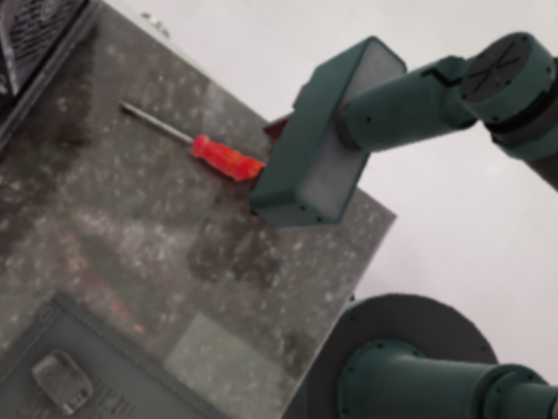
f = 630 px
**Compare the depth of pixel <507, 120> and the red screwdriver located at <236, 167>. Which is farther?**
The red screwdriver located at <236, 167>

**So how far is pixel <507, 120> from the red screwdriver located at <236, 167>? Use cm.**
Approximately 33.2cm

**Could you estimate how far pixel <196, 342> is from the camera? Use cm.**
Approximately 61.9cm

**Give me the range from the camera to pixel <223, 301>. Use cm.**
Approximately 63.6cm

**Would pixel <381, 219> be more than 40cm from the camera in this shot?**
Yep

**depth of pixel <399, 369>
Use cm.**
Approximately 121.9cm

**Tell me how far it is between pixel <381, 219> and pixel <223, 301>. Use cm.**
Approximately 20.6cm

